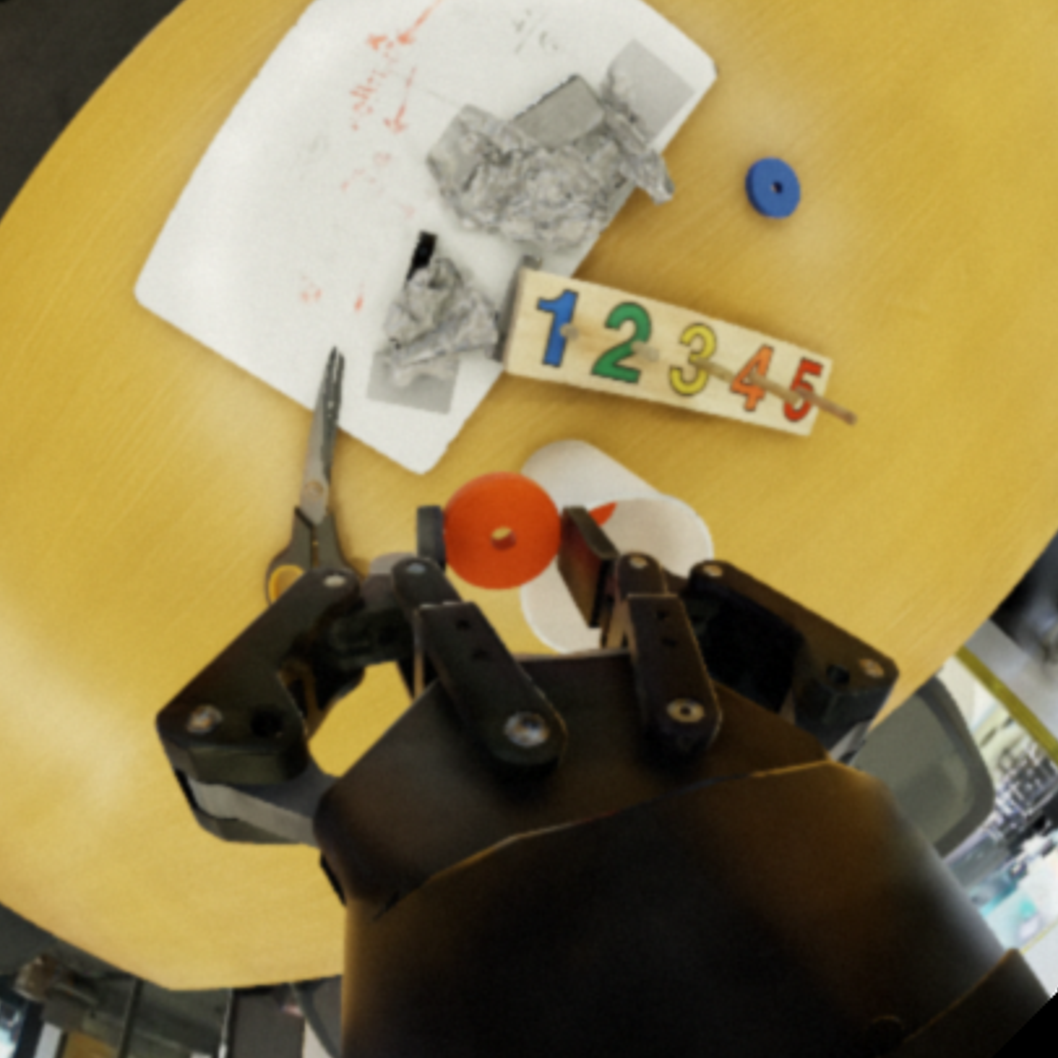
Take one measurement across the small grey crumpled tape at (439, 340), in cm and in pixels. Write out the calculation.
Real size ≈ 6.4 cm
Edge pixels: (392, 382), (472, 284)
Size in the image = √((472 − 392)² + (382 − 284)²) = 127 px
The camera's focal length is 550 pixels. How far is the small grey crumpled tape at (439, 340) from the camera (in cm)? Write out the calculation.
Depth = focal length × real size ÷ size in the image = 550 × 6.4 ÷ 127 = 27.7 cm
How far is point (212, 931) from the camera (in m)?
0.576
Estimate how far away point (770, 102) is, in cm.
24.8
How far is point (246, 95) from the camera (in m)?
0.229
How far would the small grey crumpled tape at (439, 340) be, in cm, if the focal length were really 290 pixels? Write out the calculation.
Depth = focal length × real size ÷ size in the image = 290 × 6.4 ÷ 127 = 14.6 cm
